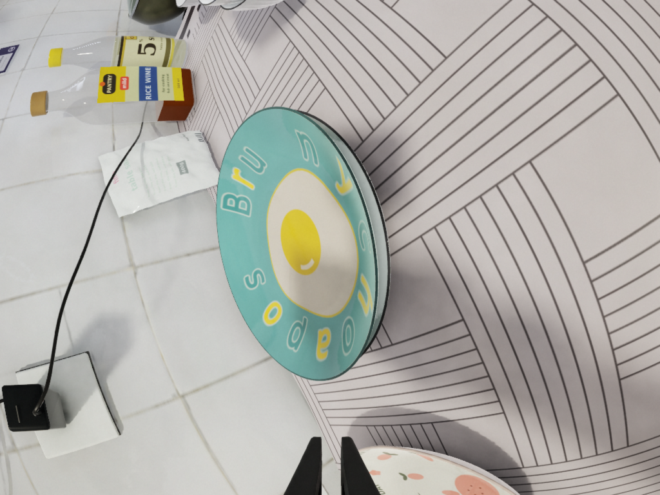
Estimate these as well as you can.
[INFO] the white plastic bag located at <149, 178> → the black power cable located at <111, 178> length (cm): 6.1
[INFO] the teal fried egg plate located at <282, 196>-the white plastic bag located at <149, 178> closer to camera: teal fried egg plate
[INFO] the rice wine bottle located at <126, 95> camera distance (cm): 28.3
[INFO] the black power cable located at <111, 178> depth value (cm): 22.9
